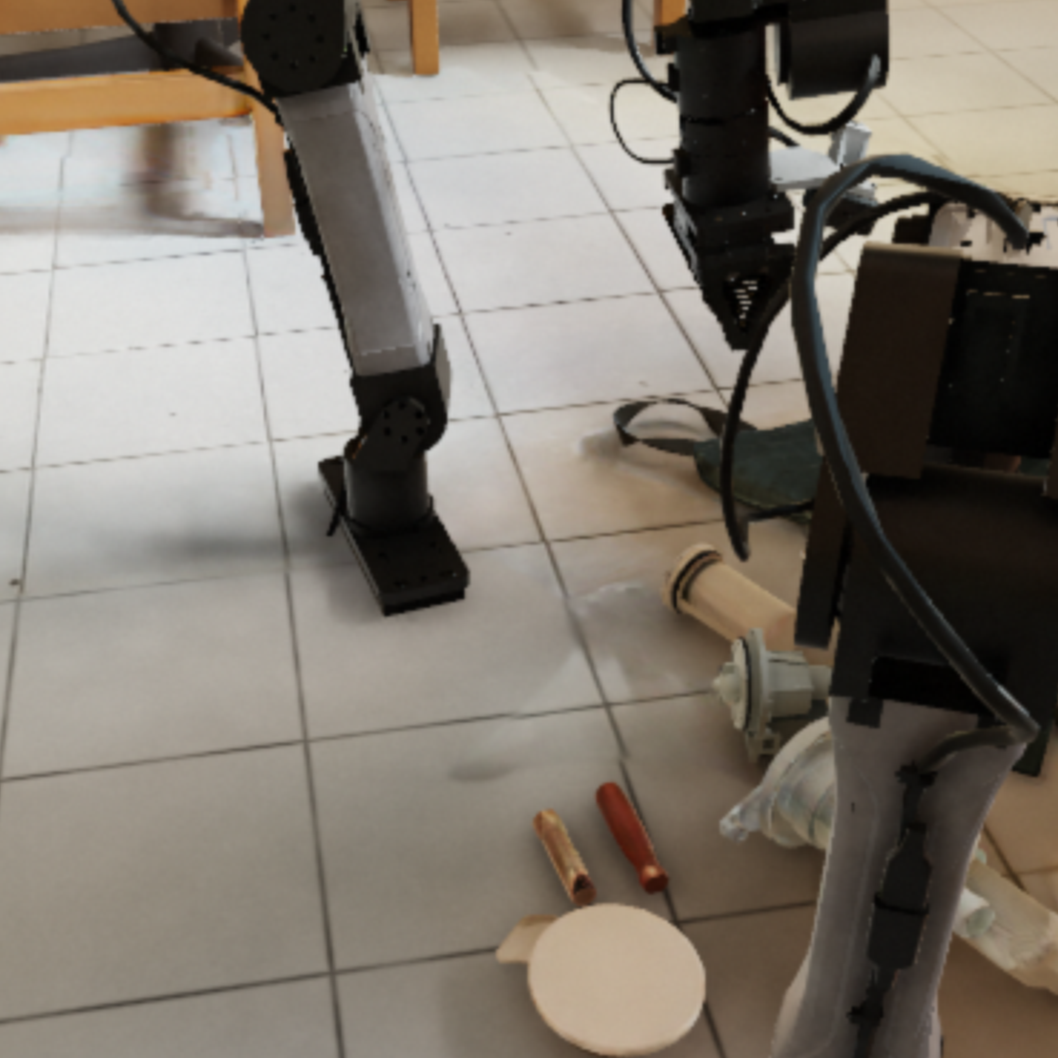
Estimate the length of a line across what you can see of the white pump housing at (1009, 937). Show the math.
Physical size ~ 3.8 cm
Edge pixels: (989, 959), (1040, 906)
Size in pixels = sqrt((1040 - 989)**2 + (959 - 906)**2) = 74 px
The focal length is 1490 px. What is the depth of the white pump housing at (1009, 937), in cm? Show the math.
Distance = focal length * physical size / size in pixels = 1490 * 3.8 / 74 = 76.5 cm
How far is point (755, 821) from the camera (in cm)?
87.9
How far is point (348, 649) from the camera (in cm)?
107.7
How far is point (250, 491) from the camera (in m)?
1.237
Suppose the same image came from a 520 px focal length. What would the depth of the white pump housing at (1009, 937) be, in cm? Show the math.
Distance = focal length * physical size / size in pixels = 520 * 3.8 / 74 = 26.7 cm
